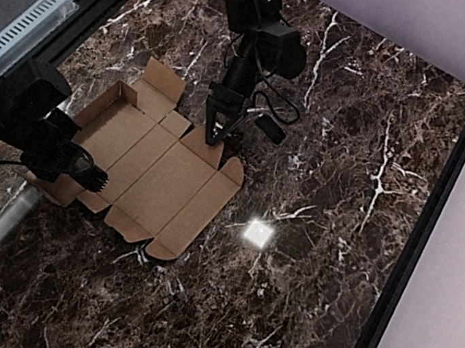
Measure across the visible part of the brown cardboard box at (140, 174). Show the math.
True size ≈ 29.4 cm
Edge pixels: (84, 107), (194, 238)
Size in pixels = √((194 − 84)² + (238 − 107)²) = 171 px
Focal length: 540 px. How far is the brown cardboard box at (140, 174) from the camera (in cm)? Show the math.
Distance = focal length × true size / size in pixels = 540 × 29.4 / 171 = 92.8 cm
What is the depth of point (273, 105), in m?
1.03
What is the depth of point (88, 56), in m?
1.02
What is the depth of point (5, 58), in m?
0.98
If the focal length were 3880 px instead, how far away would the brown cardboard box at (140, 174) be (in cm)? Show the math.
Distance = focal length × true size / size in pixels = 3880 × 29.4 / 171 = 667.1 cm
